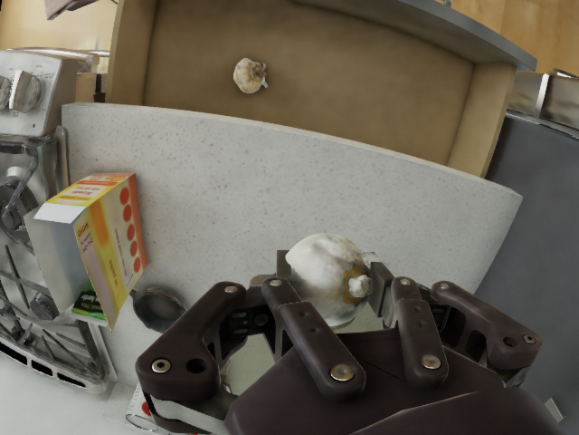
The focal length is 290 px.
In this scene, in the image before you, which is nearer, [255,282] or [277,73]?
[255,282]

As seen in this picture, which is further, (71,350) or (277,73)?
(71,350)

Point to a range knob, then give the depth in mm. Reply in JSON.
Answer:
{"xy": [23, 94], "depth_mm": 244}

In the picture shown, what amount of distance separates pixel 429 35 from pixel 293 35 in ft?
0.751

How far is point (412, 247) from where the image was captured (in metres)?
0.383

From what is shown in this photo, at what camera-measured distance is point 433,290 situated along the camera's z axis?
11.7cm

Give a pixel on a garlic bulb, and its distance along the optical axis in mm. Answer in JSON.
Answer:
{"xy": [245, 76], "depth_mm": 412}

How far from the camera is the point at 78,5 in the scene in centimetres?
38.0

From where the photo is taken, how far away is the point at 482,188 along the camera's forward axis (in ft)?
1.126

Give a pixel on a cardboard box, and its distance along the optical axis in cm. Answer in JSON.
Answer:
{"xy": [87, 230], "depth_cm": 23.5}

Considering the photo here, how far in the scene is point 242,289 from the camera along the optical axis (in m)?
0.112

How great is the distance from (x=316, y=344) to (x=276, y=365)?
13mm

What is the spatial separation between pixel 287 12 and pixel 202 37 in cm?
14.9

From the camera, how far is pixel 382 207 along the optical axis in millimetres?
356

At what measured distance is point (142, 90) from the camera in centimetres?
44.9

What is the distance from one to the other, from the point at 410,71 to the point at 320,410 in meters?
0.532

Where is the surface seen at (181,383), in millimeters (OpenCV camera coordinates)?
(-28, 43, 64)

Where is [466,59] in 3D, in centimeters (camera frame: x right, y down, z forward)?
(33.3, -29.7, 42.5)

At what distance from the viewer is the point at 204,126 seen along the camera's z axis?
31.0cm

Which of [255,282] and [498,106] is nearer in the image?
[255,282]
